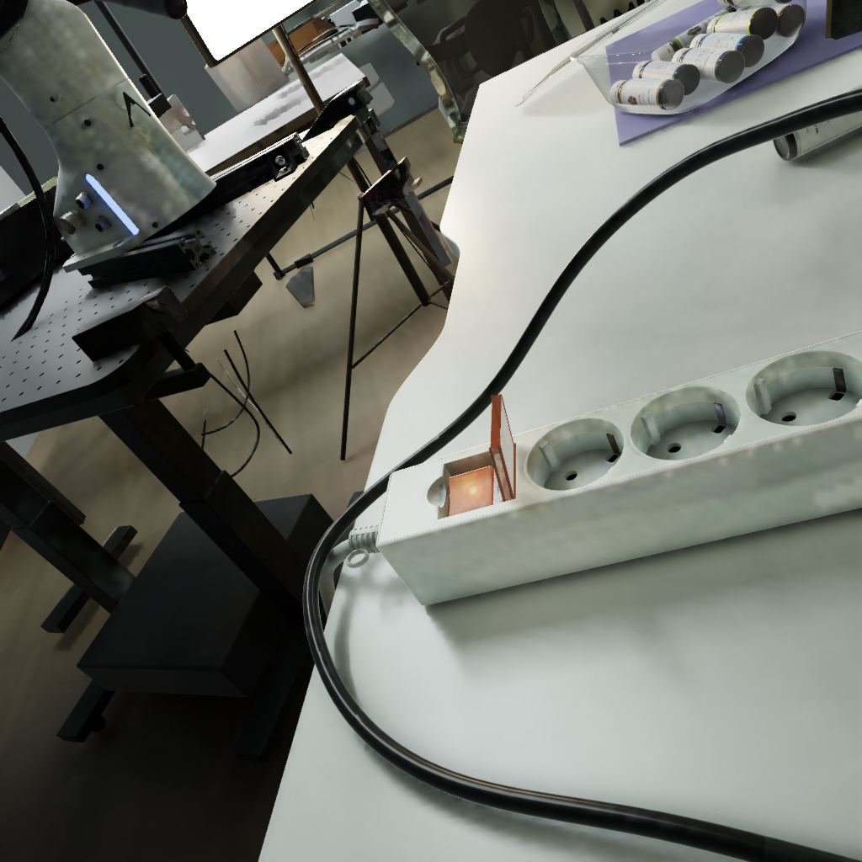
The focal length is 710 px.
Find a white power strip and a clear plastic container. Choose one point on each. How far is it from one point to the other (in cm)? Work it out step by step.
White power strip: pixel (589, 481), depth ≈ 28.3 cm
Clear plastic container: pixel (762, 25), depth ≈ 55.0 cm
Offset in the image plane ≈ 38.6 cm
Depth offset = 55.0 - 28.3 = 26.7 cm
Total distance = √(offset in the image plane² + depth offset²) = √(38.6² + 26.7²) = 46.9 cm
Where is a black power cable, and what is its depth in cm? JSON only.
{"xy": [714, 836], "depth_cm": 18.4}
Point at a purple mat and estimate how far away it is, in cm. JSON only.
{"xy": [822, 52], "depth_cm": 54.4}
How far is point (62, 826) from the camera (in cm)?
136.0
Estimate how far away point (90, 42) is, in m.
0.742
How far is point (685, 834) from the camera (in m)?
0.188
